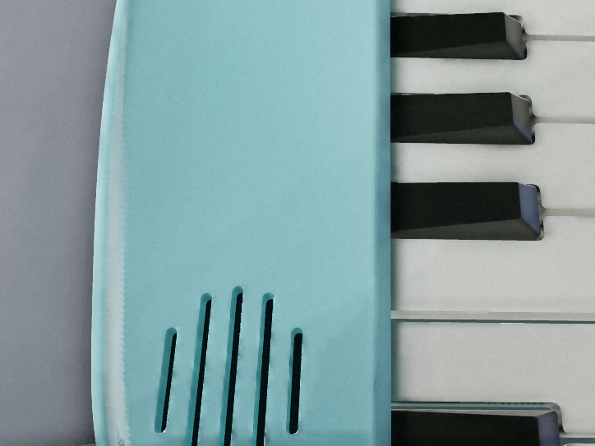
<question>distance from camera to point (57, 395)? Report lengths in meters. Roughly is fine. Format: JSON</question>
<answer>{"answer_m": 0.12}</answer>
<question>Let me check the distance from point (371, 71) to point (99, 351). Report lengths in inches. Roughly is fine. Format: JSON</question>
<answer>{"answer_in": 2}</answer>
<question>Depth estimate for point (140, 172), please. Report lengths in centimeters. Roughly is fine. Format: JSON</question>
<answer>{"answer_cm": 10}</answer>
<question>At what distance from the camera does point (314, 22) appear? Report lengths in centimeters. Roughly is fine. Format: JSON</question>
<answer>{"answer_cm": 11}</answer>
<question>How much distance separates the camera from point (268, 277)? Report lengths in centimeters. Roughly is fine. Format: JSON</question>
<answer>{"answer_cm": 10}</answer>
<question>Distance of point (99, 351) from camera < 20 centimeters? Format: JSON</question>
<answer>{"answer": true}</answer>
